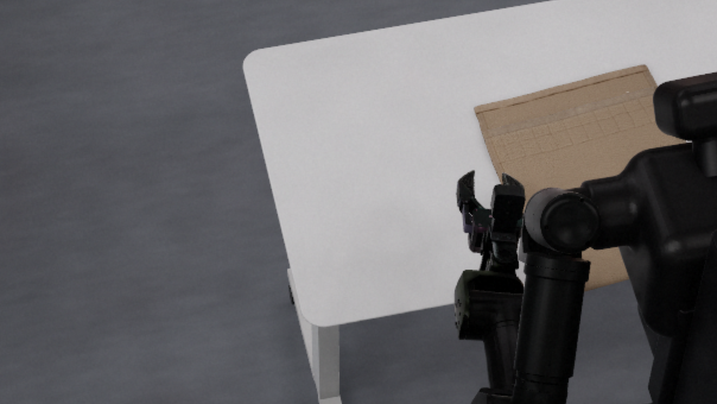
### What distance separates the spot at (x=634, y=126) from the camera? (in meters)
Somewhere near 3.88 m.

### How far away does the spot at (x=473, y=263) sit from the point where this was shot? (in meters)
It's about 3.72 m away.

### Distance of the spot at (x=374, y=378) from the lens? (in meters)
About 4.51 m.

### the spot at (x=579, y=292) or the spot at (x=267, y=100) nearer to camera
The spot at (x=579, y=292) is closer to the camera.

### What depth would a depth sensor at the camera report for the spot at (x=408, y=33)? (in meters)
4.01 m or so.

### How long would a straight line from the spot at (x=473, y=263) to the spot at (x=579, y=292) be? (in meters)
They're about 0.61 m apart.

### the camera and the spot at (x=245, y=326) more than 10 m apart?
no

